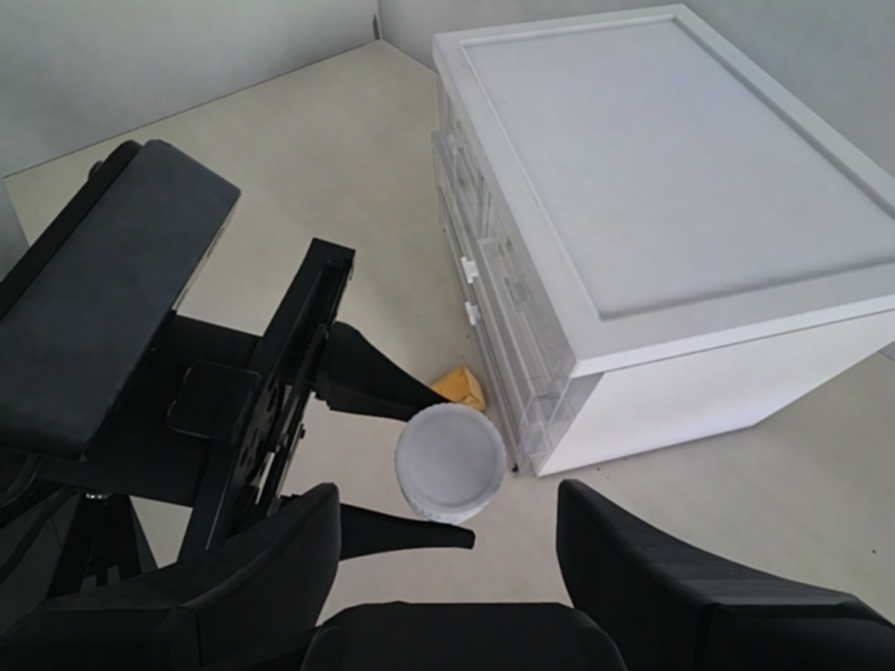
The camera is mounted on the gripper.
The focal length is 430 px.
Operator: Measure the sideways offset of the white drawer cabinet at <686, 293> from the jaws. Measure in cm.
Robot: Right by 13 cm.
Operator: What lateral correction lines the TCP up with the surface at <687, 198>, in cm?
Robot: Right by 15 cm.
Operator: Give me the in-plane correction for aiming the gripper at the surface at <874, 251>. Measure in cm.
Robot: Right by 24 cm, up by 8 cm.
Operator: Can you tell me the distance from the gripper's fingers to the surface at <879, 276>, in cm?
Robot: 27 cm.
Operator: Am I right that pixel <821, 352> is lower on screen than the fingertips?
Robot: No.
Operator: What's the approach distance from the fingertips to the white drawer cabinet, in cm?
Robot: 12 cm.
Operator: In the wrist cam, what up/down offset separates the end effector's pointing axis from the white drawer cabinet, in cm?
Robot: Up by 6 cm.
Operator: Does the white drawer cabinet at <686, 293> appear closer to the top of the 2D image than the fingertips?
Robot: Yes.
